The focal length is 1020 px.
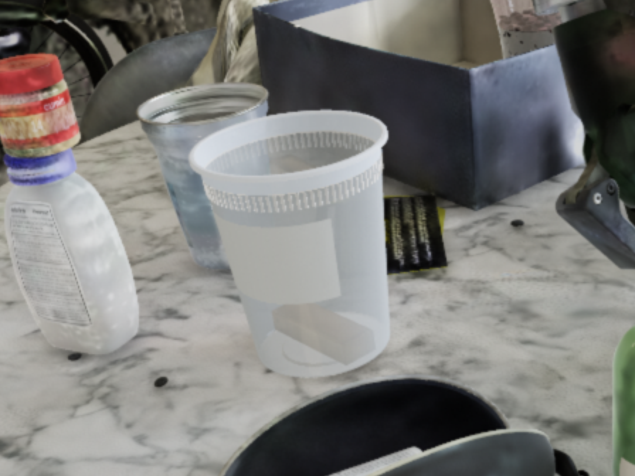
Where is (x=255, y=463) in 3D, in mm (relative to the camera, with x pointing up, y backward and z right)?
(-109, -493, -29)

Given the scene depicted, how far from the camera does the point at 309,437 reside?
508 mm

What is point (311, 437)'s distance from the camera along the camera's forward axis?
0.509m

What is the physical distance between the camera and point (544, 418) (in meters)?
0.550

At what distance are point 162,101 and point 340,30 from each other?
32.2cm

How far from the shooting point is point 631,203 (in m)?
0.518

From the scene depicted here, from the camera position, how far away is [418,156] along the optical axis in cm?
86.0

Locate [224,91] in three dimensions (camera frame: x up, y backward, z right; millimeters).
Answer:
(111, -815, -69)

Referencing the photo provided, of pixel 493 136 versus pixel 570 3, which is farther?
pixel 493 136

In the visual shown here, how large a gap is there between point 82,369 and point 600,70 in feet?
1.260

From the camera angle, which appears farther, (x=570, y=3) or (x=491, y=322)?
(x=491, y=322)

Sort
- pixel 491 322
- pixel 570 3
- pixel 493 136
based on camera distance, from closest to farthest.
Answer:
pixel 570 3 < pixel 491 322 < pixel 493 136

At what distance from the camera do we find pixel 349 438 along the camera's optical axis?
51.8 cm

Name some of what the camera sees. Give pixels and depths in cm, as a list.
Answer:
- red-capped white bottle [64, 252]: 66.0 cm
- translucent bucket [282, 233]: 58.0 cm

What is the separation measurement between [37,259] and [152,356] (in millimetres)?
93

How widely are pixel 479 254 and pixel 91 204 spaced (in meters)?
0.275

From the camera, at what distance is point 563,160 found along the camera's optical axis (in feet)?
2.862

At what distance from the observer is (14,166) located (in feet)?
2.138
